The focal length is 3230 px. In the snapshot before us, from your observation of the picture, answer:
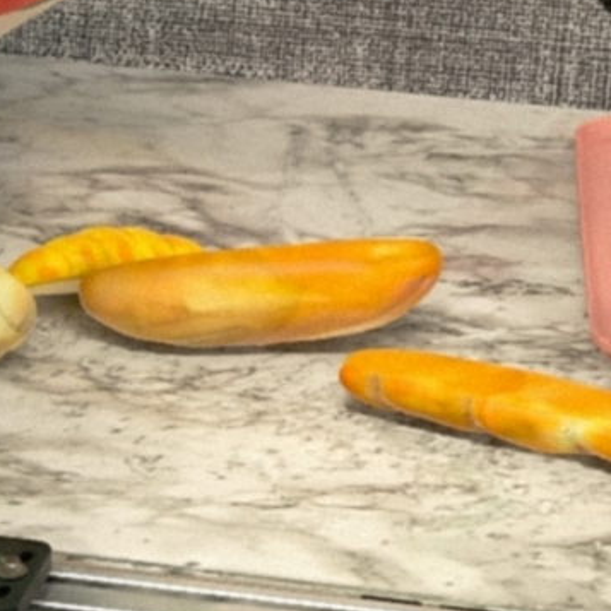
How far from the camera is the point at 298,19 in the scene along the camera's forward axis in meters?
2.21

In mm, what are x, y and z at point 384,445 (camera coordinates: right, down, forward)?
(40, 72, 1653)

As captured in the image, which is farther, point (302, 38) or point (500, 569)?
point (302, 38)

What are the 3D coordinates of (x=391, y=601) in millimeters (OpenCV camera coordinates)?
(40, 137, 1500)

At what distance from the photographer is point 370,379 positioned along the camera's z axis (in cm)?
166.8

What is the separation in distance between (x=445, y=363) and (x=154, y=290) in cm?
16.6

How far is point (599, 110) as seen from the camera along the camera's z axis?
218.0 cm

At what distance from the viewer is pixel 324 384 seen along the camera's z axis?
1722 mm

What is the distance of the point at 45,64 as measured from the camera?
2.20m

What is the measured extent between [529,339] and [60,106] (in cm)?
46.3

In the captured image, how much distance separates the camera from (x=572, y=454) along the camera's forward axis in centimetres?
164.9

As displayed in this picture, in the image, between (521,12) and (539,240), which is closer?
(539,240)

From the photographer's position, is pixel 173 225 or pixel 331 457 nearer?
pixel 331 457

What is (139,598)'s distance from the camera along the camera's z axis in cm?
149.6

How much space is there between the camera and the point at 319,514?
62.16 inches

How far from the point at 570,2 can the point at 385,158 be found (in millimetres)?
207

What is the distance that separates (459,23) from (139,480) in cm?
66.6

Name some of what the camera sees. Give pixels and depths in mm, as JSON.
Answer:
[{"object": "golden orange bread", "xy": [284, 276], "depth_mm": 1723}]
